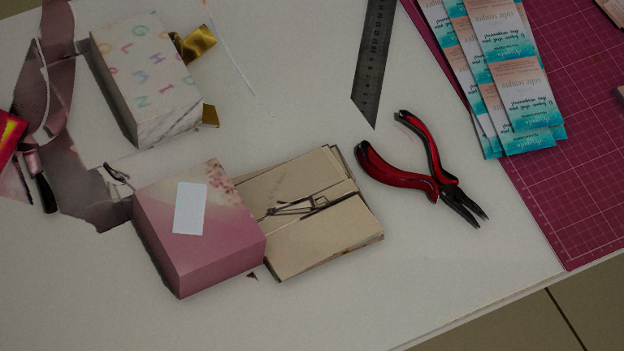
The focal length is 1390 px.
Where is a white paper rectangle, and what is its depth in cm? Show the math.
Position in the image: (191, 219)
Edge pixels: (175, 207), (204, 210)
Apparent size = √((204 − 175)² + (210 − 207)²) = 29 px
True size ≈ 2.5 cm
Distance from the camera = focal length × true size / apparent size = 1390 × 2.5 / 29 = 119.8 cm
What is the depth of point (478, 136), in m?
1.297
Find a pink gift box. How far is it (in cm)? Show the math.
Position in the image: (244, 249)
Edge pixels: (171, 176), (228, 278)
Apparent size = √((228 − 171)² + (278 − 176)²) = 117 px
True size ≈ 10.2 cm
Distance from the camera = focal length × true size / apparent size = 1390 × 10.2 / 117 = 121.2 cm
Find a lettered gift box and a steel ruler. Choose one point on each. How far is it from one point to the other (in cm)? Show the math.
Lettered gift box: pixel (140, 88), depth ≈ 124.4 cm
Steel ruler: pixel (375, 32), depth ≈ 135.0 cm
Difference across the image ≈ 22.4 cm
Depth difference = 135.0 − 124.4 = 10.6 cm
Total distance = √(difference across the image² + depth difference²) = √(22.4² + 10.6²) = 24.8 cm
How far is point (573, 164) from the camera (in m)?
1.293
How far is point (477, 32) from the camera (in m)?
1.339
